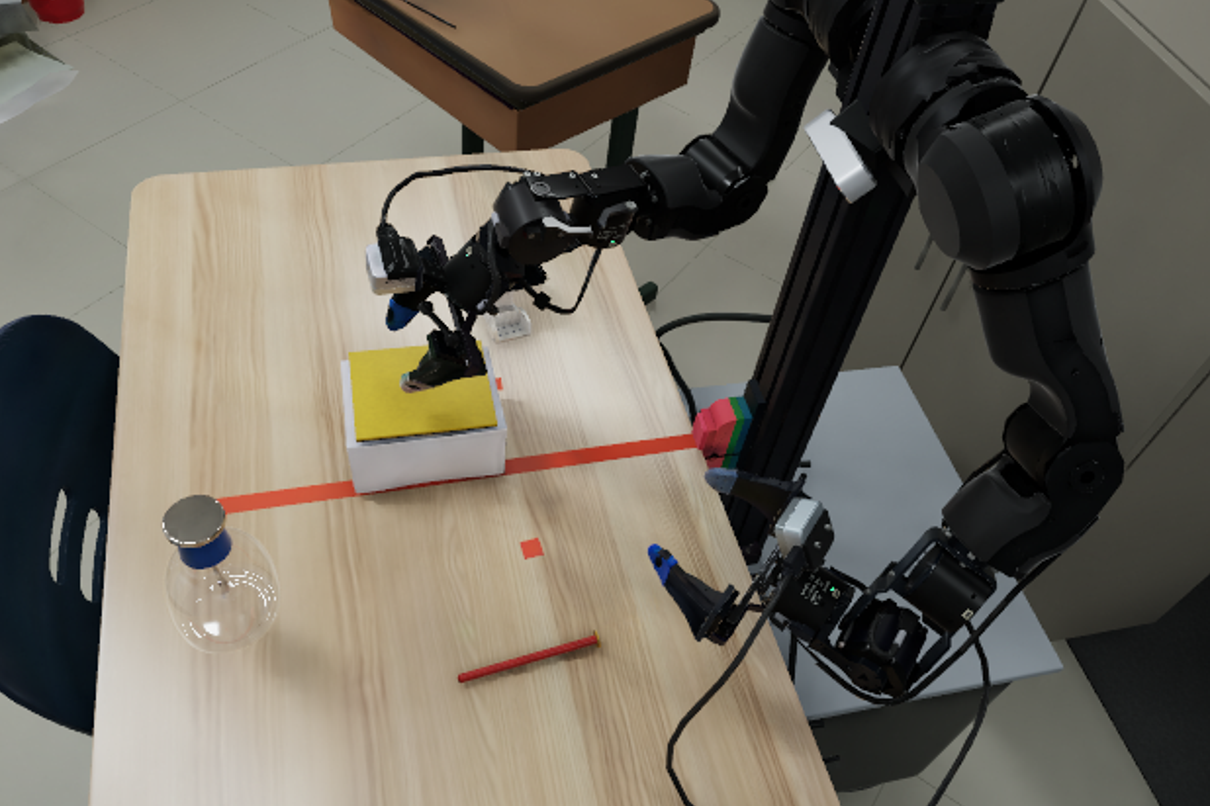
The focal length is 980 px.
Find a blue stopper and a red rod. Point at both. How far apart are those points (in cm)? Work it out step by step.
Blue stopper: at (202, 523), depth: about 78.1 cm
Red rod: at (555, 650), depth: about 90.0 cm
Offset in the image plane: about 30.5 cm
Depth offset = 90.0 - 78.1 = 11.9 cm
Total distance = sqrt(offset in the image plane^2 + depth offset^2) = sqrt(30.5^2 + 11.9^2) = 32.7 cm
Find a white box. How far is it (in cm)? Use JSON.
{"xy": [472, 460], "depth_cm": 100.3}
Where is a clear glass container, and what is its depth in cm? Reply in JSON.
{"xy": [212, 611], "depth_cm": 81.9}
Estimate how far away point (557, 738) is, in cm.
85.8
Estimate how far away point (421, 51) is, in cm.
165.2
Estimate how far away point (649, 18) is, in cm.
166.5
